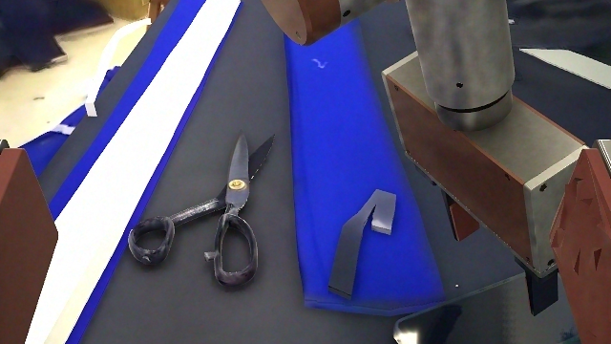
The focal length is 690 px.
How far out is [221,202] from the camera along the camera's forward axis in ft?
2.241

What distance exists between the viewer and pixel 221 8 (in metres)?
1.080

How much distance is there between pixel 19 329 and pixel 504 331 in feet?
1.632

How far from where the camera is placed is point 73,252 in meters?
0.622

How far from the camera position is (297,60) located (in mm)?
931

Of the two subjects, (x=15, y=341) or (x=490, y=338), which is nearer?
(x=15, y=341)

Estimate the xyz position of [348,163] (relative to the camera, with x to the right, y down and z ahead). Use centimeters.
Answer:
(4.6, -0.9, 73.7)

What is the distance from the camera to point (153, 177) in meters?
0.724

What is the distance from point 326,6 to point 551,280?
28.7cm

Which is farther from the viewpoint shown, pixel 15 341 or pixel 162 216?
pixel 162 216

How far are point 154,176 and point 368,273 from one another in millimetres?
260

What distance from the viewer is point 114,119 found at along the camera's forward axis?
81.6cm

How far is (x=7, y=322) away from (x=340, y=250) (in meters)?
0.525

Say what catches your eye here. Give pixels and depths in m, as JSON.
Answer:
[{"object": "long white strip", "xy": [60, 337], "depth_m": 0.546}, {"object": "white paper offcut", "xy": [574, 61], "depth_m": 0.960}, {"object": "long blue strip", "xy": [176, 20], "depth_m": 1.052}, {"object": "black scissors", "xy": [232, 200], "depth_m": 0.678}]

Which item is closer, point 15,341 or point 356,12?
point 15,341

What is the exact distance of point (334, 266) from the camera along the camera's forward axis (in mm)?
600

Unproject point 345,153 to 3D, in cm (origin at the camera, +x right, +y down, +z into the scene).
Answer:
(4.3, -2.0, 75.3)

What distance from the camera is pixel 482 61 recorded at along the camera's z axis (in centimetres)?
37.4
